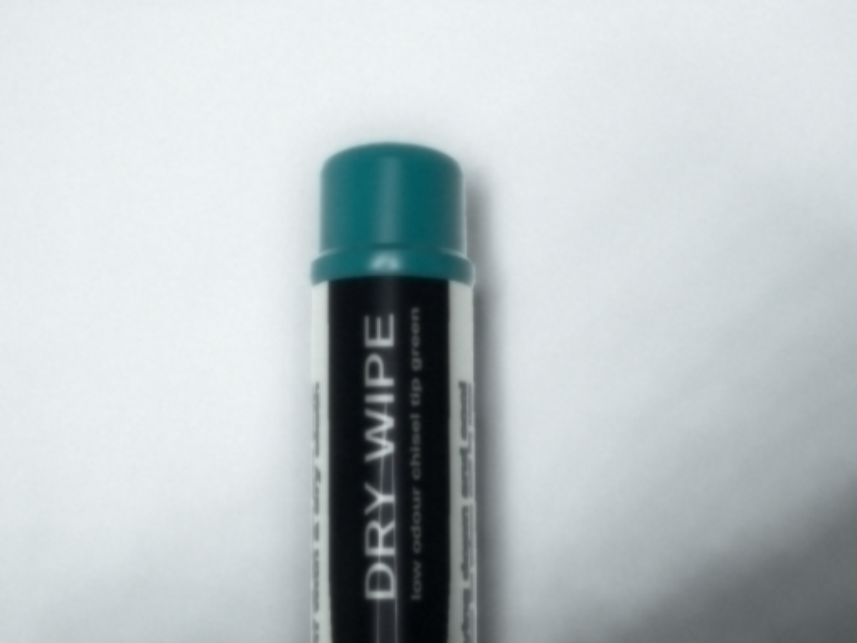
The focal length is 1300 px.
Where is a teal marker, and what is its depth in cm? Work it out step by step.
Position in the image: (401, 323)
Edges: (310, 549), (476, 549)
Apparent size = 476 − 310 = 166 px
True size ≈ 1.6 cm
Depth = focal length × true size ÷ apparent size = 1300 × 1.6 ÷ 166 = 12.5 cm
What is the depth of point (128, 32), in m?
0.135
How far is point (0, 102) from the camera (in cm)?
13.5
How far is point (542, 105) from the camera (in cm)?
13.5
